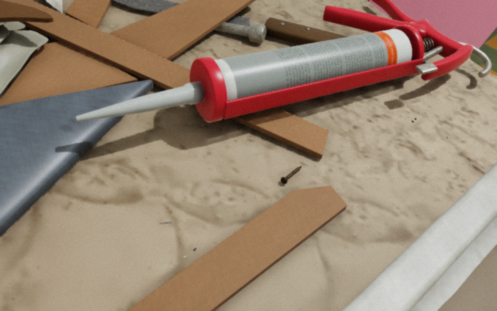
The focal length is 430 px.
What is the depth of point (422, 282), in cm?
21.0
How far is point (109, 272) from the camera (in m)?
0.29
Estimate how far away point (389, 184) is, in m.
0.37
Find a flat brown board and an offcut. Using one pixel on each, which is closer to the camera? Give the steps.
Flat brown board: pixel (7, 12), depth ≈ 39.4 cm
Offcut: pixel (208, 284), depth ≈ 28.3 cm
Depths: 28.3 < 39.4
Answer: offcut
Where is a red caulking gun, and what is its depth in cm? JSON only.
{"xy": [330, 59], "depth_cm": 39.5}
